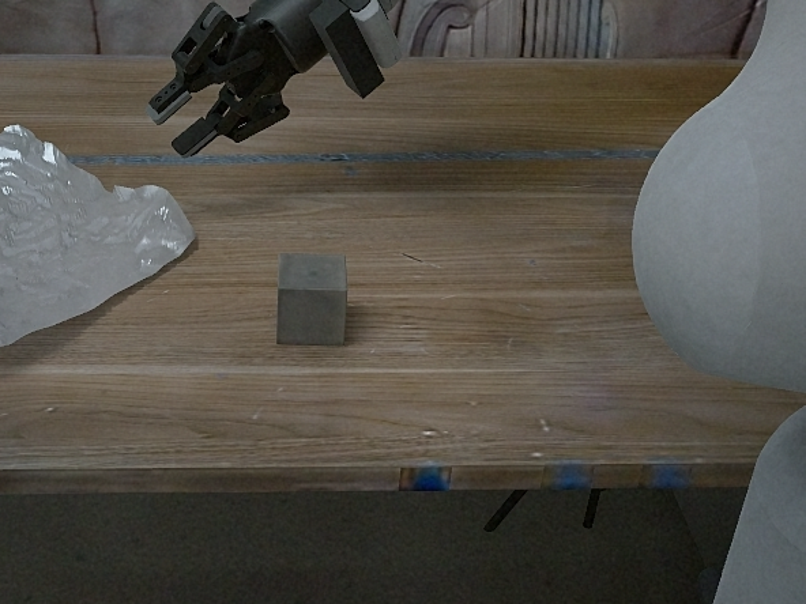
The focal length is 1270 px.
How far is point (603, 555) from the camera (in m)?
2.008
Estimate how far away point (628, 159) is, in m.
1.288
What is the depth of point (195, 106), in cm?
136.5
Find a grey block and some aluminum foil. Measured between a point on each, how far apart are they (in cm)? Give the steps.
Grey block: pixel (305, 282), depth ≈ 97.9 cm
Aluminum foil: pixel (19, 219), depth ≈ 113.0 cm
Offset across the image ≈ 25.8 cm
Depth offset = 113.0 - 97.9 = 15.1 cm
Straight-line distance = √(offset across the image² + depth offset²) = √(25.8² + 15.1²) = 29.9 cm
